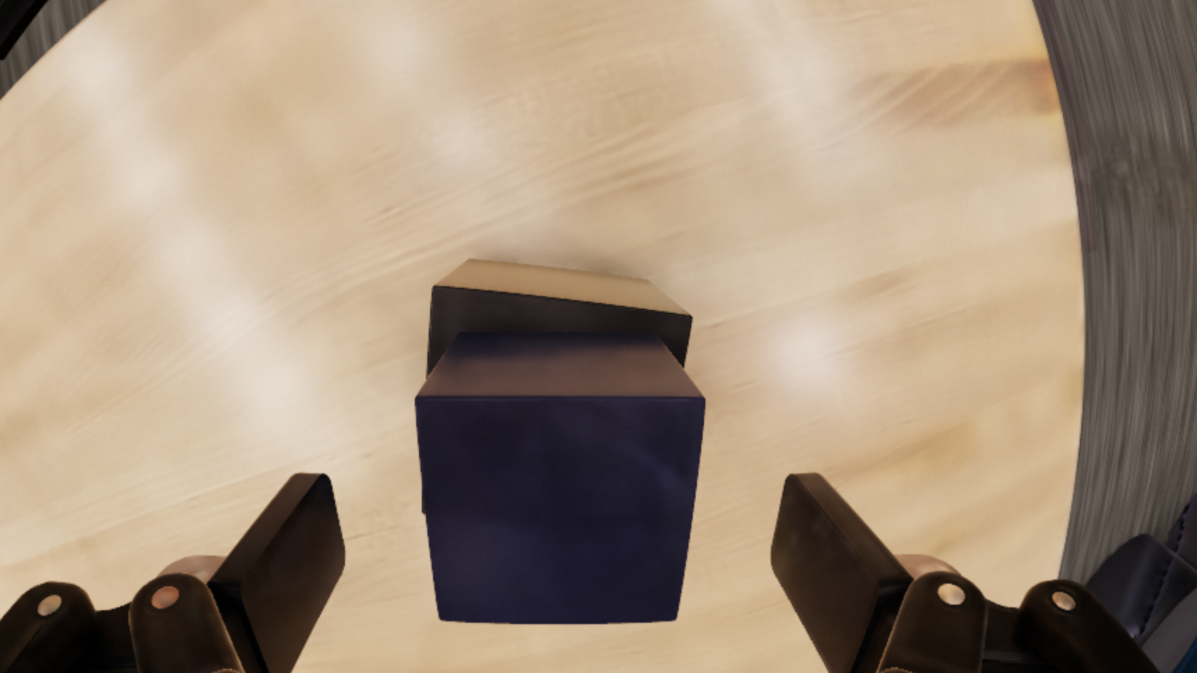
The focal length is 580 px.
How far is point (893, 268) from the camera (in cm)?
20.0
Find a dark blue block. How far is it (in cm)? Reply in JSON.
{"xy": [528, 457], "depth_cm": 9.8}
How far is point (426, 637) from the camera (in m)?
0.264
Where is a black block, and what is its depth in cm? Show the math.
Pixel: (460, 291)
Endpoints: (429, 319), (684, 308)
Size in the image = √((684 − 429)² + (319 − 308)²) = 255 px
Physical size ≈ 6.6 cm
Depth = focal length × physical size ÷ size in the image = 580 × 6.6 ÷ 255 = 15.0 cm
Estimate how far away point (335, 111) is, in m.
0.181
